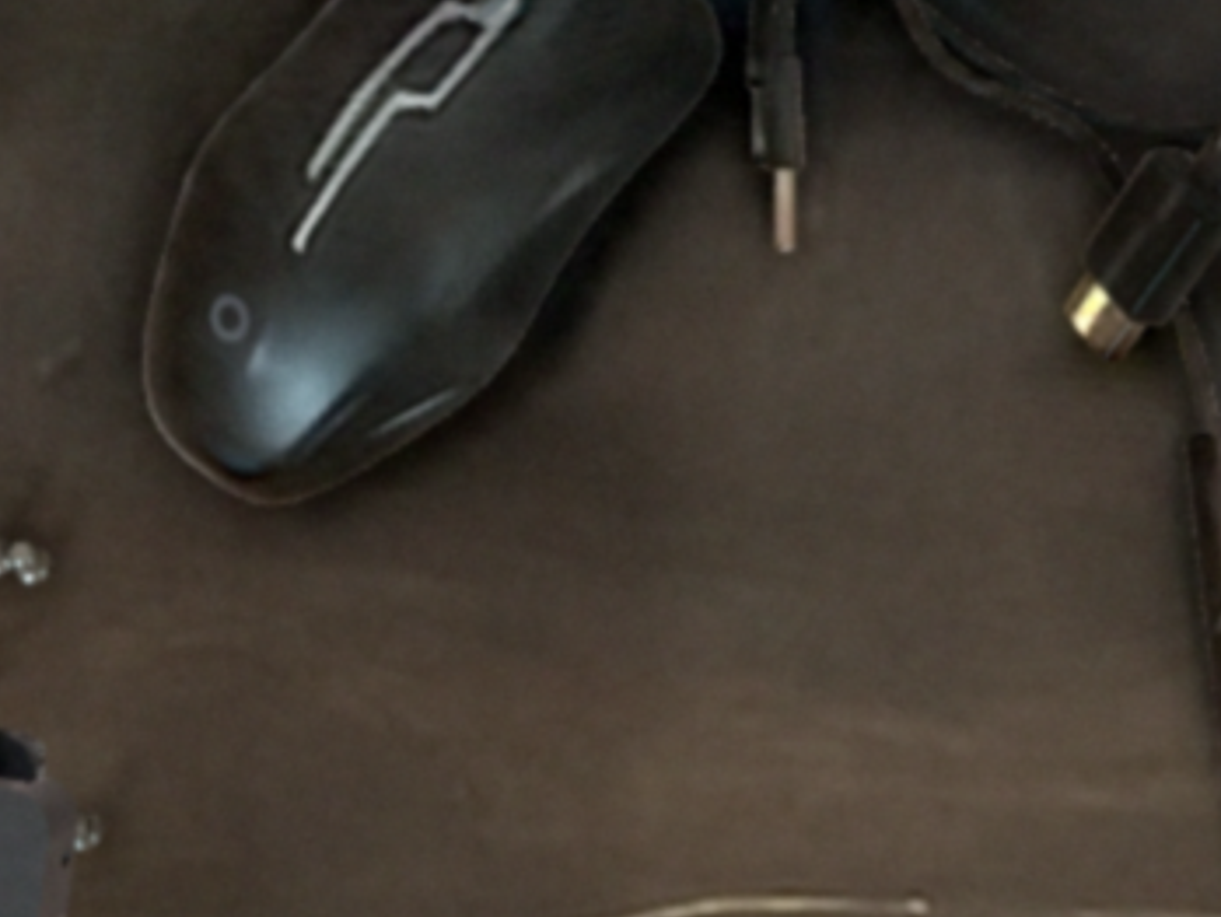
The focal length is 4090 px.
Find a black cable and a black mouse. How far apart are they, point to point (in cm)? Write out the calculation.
Black cable: at (1117, 295), depth ≈ 69.0 cm
Black mouse: at (390, 288), depth ≈ 70.1 cm
Offset in the image plane ≈ 12.2 cm
Depth offset = 70.1 - 69.0 = 1.1 cm
Distance = √(offset in the image plane² + depth offset²) = √(12.2² + 1.1²) = 12.2 cm
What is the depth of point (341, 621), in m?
0.722
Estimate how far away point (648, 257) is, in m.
0.728
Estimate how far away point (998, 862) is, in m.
0.684
